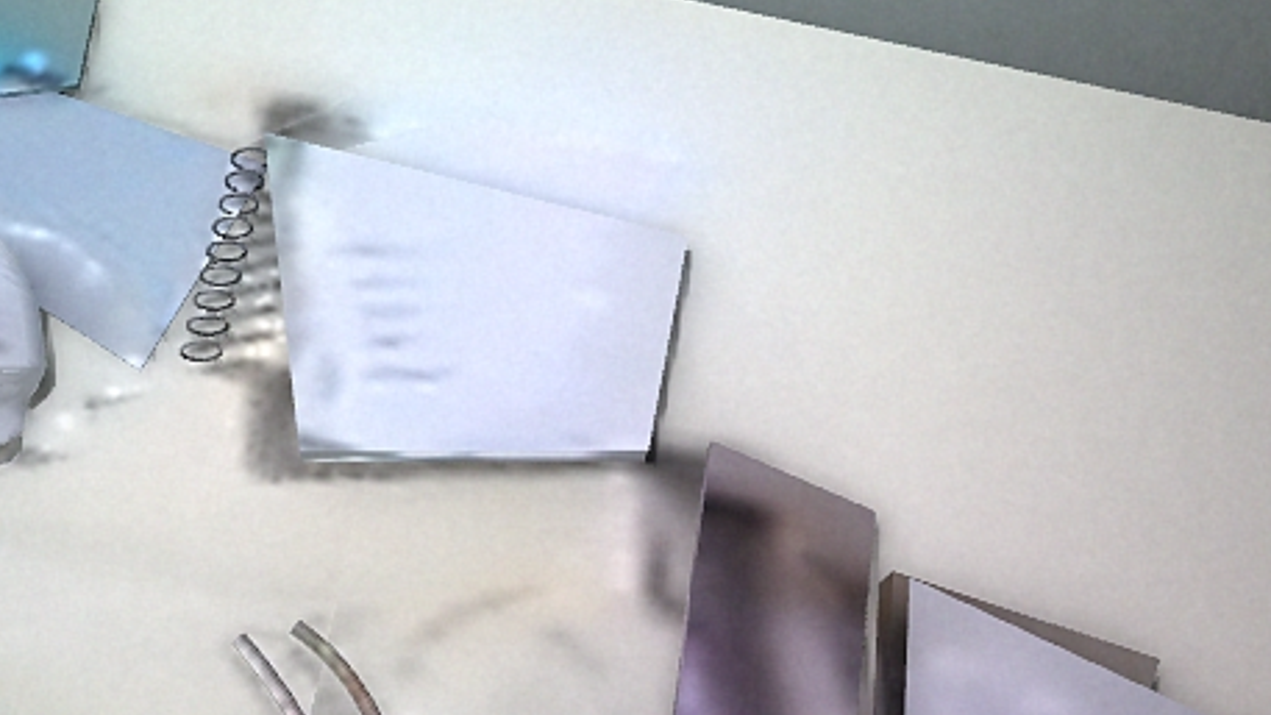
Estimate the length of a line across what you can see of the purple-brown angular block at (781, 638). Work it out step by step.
Actual size ≈ 6.9 cm
Edge pixels: (684, 626), (862, 649)
Apparent size = √((862 - 684)² + (649 - 626)²) = 179 px
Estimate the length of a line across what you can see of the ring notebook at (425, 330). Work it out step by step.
Actual size ≈ 16.0 cm
Edge pixels: (283, 296), (659, 386)
Apparent size = √((659 - 283)² + (386 - 296)²) = 387 px
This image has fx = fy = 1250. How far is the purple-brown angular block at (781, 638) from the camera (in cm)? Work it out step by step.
Distance from the camera = focal length × actual size / apparent size = 1250 × 6.9 / 179 = 48.2 cm
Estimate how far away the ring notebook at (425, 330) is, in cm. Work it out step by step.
Distance from the camera = focal length × actual size / apparent size = 1250 × 16.0 / 387 = 51.7 cm
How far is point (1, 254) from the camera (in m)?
0.509
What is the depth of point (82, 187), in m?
0.547
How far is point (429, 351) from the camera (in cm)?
51.7
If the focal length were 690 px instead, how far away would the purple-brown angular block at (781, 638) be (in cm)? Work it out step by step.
Distance from the camera = focal length × actual size / apparent size = 690 × 6.9 / 179 = 26.6 cm
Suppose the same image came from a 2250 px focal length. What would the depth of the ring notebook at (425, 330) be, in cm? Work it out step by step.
Distance from the camera = focal length × actual size / apparent size = 2250 × 16.0 / 387 = 93.0 cm
